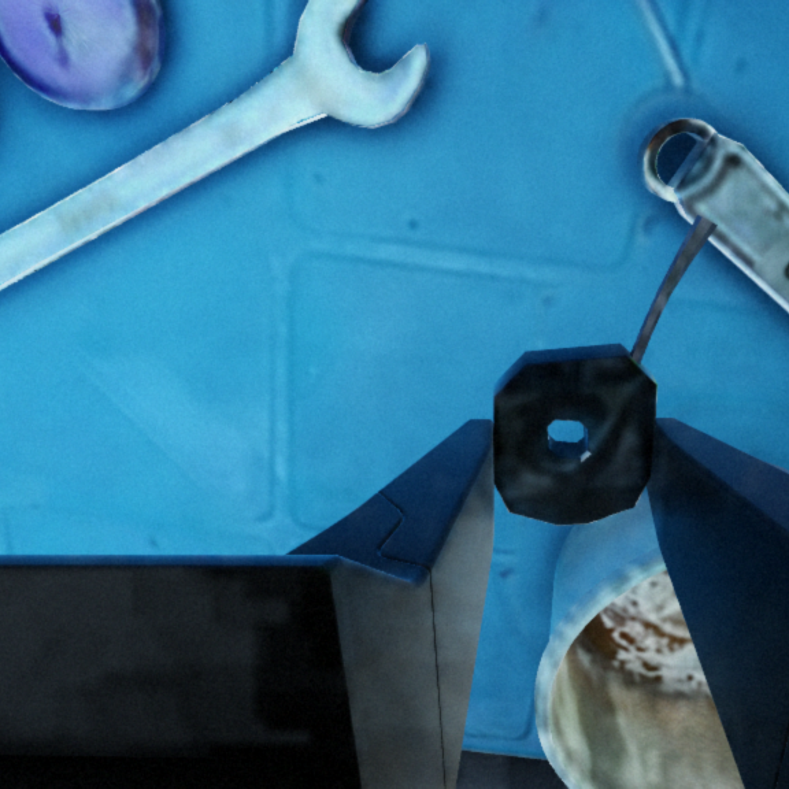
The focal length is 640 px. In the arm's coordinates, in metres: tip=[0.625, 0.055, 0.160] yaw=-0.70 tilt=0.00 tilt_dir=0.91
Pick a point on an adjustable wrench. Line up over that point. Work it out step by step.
Adjustable wrench: pixel (777, 239)
Where the gripper would land: (536, 320)
Error right in the picture ≈ 0.057 m
Error up in the picture ≈ 0.022 m
Picture right, in the arm's axes = (cos(yaw), sin(yaw)) = (cos(-0.70), sin(-0.70)) = (0.765, -0.644)
Picture up, in the arm's axes = (-sin(yaw), cos(yaw)) = (0.644, 0.765)
Move = error right × picture right + error up × picture up = 0.057 × (0.765, -0.644) + 0.022 × (0.644, 0.765) = (0.058, -0.020) m
Goal = tip + move = (0.625, 0.055) + (0.058, -0.020) = (0.683, 0.035) m
Distance to move = √(0.058² + (-0.020)²) = 0.061 m
Already lined up (within 0.02 m)? 0.061 ≥ 0.02, so no
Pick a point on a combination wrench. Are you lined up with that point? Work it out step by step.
Combination wrench: pixel (174, 163)
Where the gripper would land: (536, 320)
Error right in the picture ≈ -0.089 m
Error up in the picture ≈ 0.043 m
Picture right, in the arm's axes = (cos(yaw), sin(yaw)) = (cos(-0.70), sin(-0.70)) = (0.765, -0.644)
Picture up, in the arm's axes = (-sin(yaw), cos(yaw)) = (0.644, 0.765)
Move = error right × picture right + error up × picture up = -0.089 × (0.765, -0.644) + 0.043 × (0.644, 0.765) = (-0.040, 0.090) m
Goal = tip + move = (0.625, 0.055) + (-0.040, 0.090) = (0.585, 0.145) m
Distance to move = √((-0.040)² + 0.090²) = 0.098 m
Lined up (within 0.02 m)? 0.098 ≥ 0.02, so no
